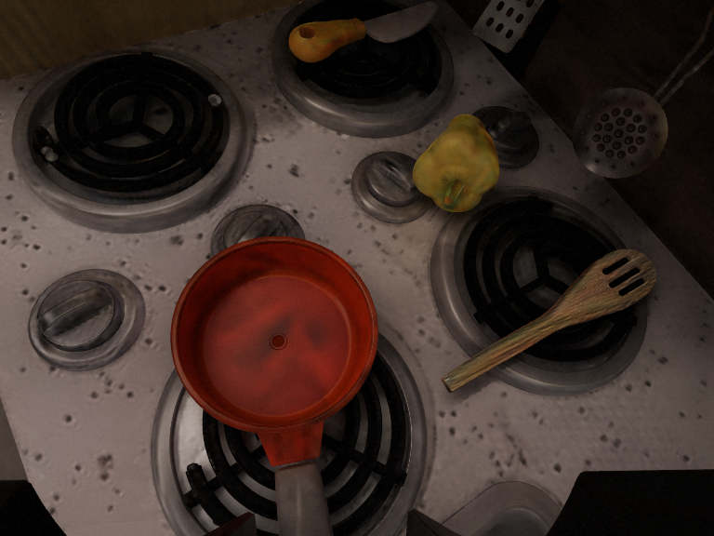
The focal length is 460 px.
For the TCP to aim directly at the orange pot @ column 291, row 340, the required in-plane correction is 2.2 centimeters to the left and 0.9 centimeters up.
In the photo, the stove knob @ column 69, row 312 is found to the left of the gripper.
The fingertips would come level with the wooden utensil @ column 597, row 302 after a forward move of 12.6 centimeters.
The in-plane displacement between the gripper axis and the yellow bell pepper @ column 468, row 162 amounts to 7.5 centimeters to the right and 8.3 centimeters up.
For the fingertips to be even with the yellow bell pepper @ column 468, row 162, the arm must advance 15.7 centimeters.
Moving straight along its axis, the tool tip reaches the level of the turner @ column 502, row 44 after 20.7 centimeters.
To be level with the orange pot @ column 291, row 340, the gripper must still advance 9.4 centimeters.
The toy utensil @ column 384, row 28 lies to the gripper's right.
